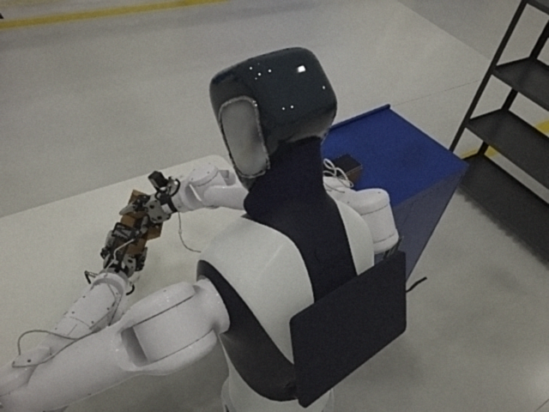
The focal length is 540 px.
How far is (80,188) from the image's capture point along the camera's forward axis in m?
2.796

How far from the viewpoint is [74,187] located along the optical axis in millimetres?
2793

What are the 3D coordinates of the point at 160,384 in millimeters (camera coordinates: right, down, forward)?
(-442, 693, 2107)

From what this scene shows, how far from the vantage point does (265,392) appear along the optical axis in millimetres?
1044

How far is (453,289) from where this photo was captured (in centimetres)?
272.1

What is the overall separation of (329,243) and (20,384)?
0.558 metres

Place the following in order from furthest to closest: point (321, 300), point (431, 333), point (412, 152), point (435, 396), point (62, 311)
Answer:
point (431, 333), point (435, 396), point (412, 152), point (62, 311), point (321, 300)

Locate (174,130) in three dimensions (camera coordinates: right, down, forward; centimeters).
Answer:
(-60.6, -46.0, 328.2)

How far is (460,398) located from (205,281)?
1.778 metres

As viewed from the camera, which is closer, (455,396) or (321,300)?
(321,300)

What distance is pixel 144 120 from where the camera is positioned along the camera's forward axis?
330.0cm

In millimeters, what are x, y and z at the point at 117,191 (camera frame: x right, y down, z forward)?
(-528, -48, 1827)

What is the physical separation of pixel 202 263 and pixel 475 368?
189.2 cm

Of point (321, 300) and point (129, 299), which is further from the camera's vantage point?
point (129, 299)

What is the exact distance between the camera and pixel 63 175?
284.3 cm

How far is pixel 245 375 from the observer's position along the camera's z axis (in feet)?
3.390

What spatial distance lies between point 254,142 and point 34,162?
2413 mm

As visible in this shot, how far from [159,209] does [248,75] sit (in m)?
0.687

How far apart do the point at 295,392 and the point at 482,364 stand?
1.679 m

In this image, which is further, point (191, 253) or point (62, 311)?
point (191, 253)

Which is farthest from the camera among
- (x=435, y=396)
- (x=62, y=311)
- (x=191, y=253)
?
(x=435, y=396)

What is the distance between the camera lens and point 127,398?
6.705ft

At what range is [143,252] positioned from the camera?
142.6 cm
